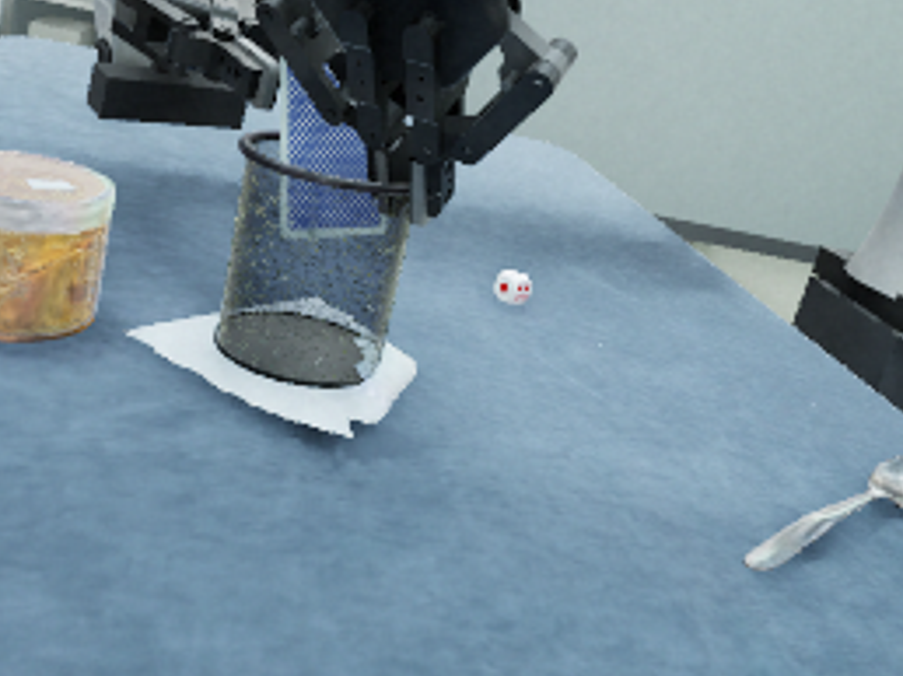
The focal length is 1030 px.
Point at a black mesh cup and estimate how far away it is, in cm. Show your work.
Location: (288, 229)
Opposite edges: (231, 251), (399, 273)
Apparent size = √((399 - 231)² + (273 - 251)²) = 169 px
True size ≈ 7.6 cm
Depth = focal length · true size / apparent size = 1030 · 7.6 / 169 = 46.3 cm
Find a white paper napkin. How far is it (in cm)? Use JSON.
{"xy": [190, 348], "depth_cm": 47.3}
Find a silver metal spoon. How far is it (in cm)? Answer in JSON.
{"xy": [901, 474], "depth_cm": 49.5}
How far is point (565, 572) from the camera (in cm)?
36.6
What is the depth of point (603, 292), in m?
0.713
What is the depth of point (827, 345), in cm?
85.8
